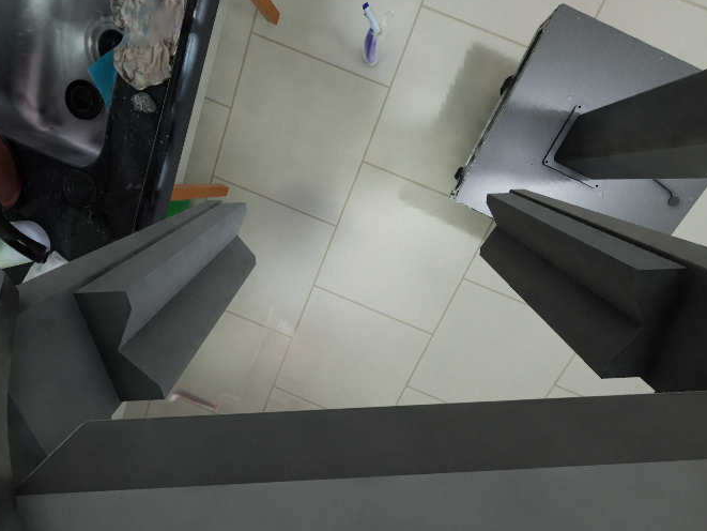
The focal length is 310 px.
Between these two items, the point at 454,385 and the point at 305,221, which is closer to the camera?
the point at 305,221

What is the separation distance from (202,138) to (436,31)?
1.094m

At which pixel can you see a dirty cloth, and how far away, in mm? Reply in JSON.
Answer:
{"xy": [150, 56], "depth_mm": 482}

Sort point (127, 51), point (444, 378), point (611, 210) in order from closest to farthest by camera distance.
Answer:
point (127, 51) < point (611, 210) < point (444, 378)

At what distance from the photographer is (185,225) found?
75 millimetres

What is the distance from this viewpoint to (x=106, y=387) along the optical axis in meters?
0.052

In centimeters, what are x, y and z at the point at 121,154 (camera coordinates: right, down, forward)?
(-40.6, -19.6, 54.5)

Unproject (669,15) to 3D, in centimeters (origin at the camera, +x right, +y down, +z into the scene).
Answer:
(115.1, -91.2, 104.9)

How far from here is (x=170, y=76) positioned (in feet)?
1.565

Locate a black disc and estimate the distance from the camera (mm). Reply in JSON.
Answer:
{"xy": [83, 108], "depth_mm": 664}

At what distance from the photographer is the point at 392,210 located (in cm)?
137.0

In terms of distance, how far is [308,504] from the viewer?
0.018 meters

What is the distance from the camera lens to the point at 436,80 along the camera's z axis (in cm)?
120.7

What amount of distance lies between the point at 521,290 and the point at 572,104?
103.9 centimetres

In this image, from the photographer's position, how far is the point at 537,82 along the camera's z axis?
2.683ft

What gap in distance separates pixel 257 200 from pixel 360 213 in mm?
489

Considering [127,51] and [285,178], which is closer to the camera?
[127,51]

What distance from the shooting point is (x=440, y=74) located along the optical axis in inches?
47.23

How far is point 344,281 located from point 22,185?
3.585 feet
